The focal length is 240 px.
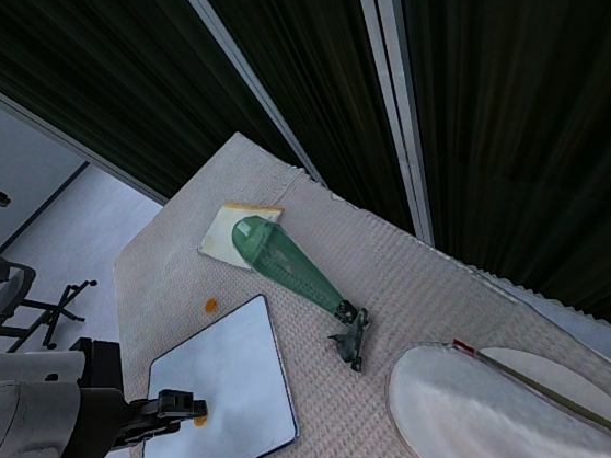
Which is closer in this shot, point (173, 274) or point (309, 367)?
point (309, 367)

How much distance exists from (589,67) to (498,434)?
1.270ft

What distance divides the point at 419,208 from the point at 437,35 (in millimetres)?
441

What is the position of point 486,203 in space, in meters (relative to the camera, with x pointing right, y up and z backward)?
(0.412, 0.057, -0.531)

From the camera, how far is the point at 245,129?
962mm

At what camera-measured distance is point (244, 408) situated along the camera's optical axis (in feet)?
1.186

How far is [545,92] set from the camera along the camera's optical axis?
30.4 cm

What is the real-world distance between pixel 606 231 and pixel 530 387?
16.54 inches

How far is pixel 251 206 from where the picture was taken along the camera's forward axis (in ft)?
1.981

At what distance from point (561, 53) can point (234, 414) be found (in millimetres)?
634

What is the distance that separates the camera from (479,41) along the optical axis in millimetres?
306

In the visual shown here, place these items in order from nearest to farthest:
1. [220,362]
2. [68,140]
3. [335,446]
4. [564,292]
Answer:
[335,446], [220,362], [564,292], [68,140]

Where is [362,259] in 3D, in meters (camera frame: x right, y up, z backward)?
(0.097, -0.051, -0.395)

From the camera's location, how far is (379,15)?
34.0 centimetres

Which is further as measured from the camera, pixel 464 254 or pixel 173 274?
pixel 464 254

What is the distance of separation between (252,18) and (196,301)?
65.3cm

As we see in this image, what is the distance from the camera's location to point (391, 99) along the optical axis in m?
0.441

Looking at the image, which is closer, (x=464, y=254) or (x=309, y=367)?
(x=309, y=367)

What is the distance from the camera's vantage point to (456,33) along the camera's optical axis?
1.034 ft

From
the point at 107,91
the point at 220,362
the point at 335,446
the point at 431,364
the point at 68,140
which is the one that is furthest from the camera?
the point at 68,140

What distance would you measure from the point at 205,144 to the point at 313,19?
73.2cm

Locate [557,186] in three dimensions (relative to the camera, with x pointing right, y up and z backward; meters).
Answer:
(0.428, 0.071, -0.395)

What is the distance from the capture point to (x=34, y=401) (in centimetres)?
21.7
